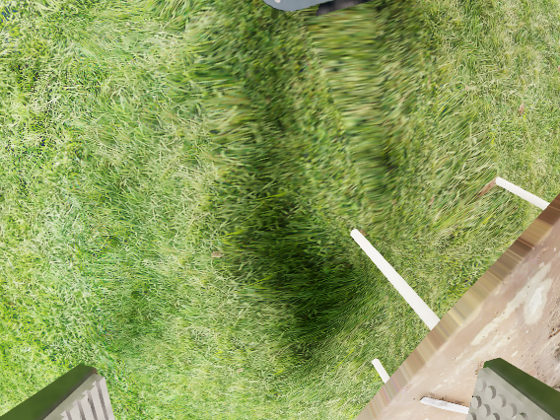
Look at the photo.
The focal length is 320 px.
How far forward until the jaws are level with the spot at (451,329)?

219 mm

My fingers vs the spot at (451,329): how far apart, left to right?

right by 178 mm

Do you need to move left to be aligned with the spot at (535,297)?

no

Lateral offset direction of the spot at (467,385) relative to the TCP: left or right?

right

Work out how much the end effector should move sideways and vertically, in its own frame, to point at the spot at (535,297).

right by 291 mm; down by 72 mm

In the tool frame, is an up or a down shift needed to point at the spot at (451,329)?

down

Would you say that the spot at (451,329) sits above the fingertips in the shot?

yes

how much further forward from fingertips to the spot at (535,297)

206 mm

